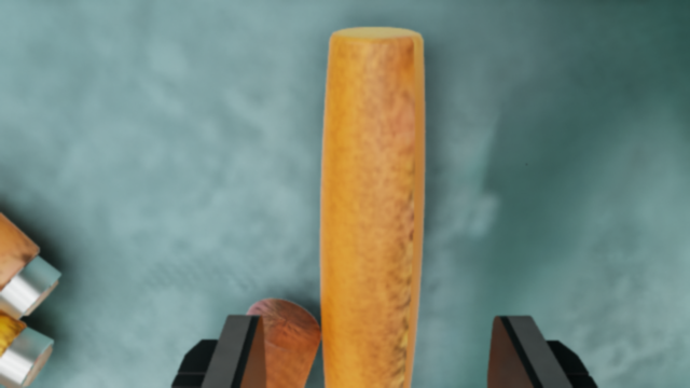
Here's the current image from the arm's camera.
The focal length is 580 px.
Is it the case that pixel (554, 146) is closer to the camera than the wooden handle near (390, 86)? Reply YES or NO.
NO
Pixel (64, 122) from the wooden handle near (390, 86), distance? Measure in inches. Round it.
4 inches
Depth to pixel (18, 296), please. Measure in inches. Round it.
6 inches
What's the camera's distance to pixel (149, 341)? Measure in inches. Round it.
8 inches
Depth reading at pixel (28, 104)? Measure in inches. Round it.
6 inches
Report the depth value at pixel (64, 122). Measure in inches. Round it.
7 inches
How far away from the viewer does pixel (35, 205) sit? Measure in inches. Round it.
7 inches
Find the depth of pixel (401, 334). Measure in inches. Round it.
7 inches
